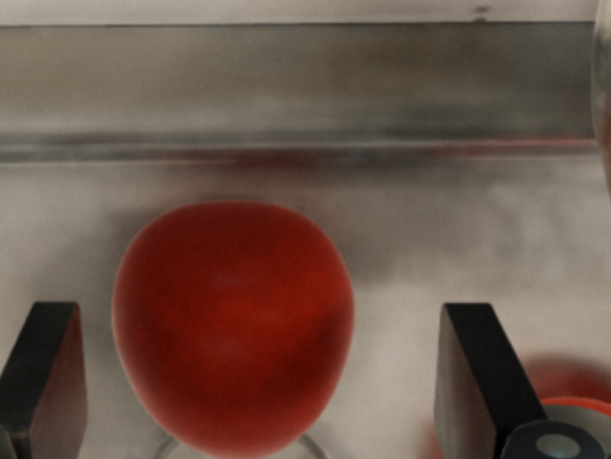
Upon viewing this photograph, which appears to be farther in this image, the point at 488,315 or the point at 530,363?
the point at 530,363

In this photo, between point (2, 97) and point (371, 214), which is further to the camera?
point (371, 214)

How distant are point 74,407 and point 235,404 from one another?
2.6cm

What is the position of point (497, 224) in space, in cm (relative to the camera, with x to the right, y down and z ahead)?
(3.6, -0.1, 21.2)

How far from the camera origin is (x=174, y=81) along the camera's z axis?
138mm

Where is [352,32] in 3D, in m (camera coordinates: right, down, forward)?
(0.006, -0.024, 0.139)

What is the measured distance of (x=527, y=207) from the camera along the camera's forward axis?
21.2cm

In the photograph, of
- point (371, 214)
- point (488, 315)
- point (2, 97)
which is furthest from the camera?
point (371, 214)

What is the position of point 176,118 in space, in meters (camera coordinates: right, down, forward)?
(-0.016, -0.014, 0.139)

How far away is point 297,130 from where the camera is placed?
14.0cm

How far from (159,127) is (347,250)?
79 mm

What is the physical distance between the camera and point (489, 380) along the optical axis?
14.7cm

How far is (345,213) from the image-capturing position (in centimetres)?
21.0

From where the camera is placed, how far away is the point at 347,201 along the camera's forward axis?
8.27 inches

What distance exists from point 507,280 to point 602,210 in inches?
0.86

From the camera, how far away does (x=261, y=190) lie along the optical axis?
0.685 ft

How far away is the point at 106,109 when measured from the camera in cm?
13.8

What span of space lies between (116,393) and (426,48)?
0.347ft

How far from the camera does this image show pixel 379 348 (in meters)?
0.216

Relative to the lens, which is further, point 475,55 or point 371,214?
point 371,214

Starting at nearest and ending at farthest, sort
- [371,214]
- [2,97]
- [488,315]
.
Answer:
[2,97]
[488,315]
[371,214]

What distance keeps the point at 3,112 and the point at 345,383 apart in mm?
101
